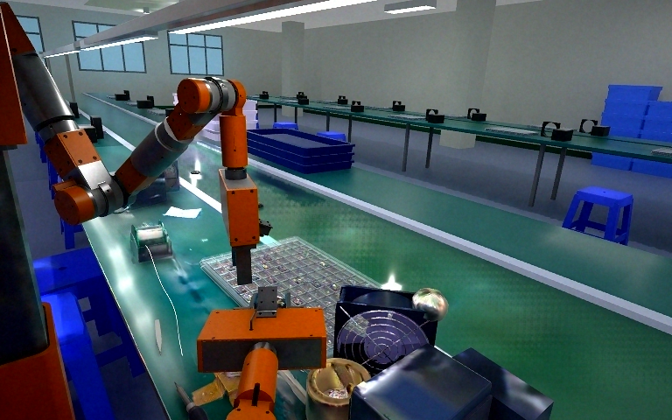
Give me the range from the camera to the dark fume fan near <384, 339>. [millimeters]
Answer: 608
Less than 1000 millimetres from the camera: is that where the point at <481, 348> is? True or false?
Answer: True
I wonder if the solder spool holder near <145, 236> is further away from the camera than the soldering iron near <202, 415>. True or false?
Answer: True
How far does the camera sit from the point at <433, 225>? [millimeters]
Answer: 1377
From this vantage point, how far off is the point at <520, 244>? [millimeters]
Answer: 1242
